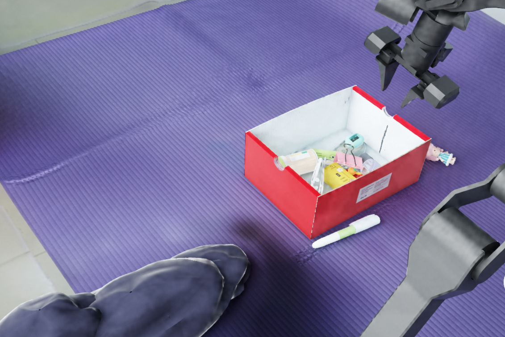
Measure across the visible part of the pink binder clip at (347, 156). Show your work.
Real span ~ 5.1 cm
Endpoints: (336, 152), (362, 161)
Span in pixels = sqrt((362 - 336)**2 + (161 - 152)**2) = 28 px
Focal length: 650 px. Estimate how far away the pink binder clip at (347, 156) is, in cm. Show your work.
Distance from the camera = focal length * real span / span in pixels = 650 * 5.1 / 28 = 118.4 cm
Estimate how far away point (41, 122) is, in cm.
133.9
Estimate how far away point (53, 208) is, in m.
1.16
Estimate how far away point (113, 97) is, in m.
1.41
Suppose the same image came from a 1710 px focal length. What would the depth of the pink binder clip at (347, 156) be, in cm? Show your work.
Distance from the camera = focal length * real span / span in pixels = 1710 * 5.1 / 28 = 311.5 cm
